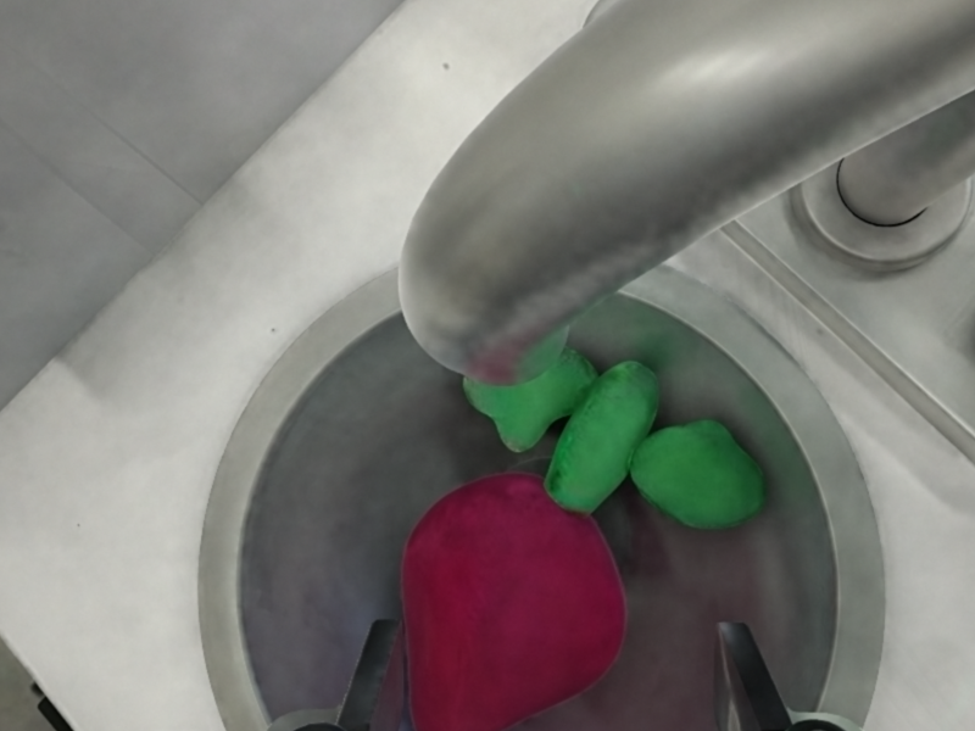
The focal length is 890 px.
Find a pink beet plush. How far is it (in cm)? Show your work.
Position in the image: (479, 634)
Edge pixels: (407, 662), (658, 393)
Apparent span = √((658 - 407)² + (662 - 393)²) = 368 px
Real span ≈ 9.9 cm
Distance from the camera = focal length × real span / apparent span = 890 × 9.9 / 368 = 23.9 cm
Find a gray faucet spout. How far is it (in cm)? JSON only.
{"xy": [703, 72], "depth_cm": 6.0}
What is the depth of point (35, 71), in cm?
16.2
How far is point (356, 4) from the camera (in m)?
0.225
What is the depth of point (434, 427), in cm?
27.1
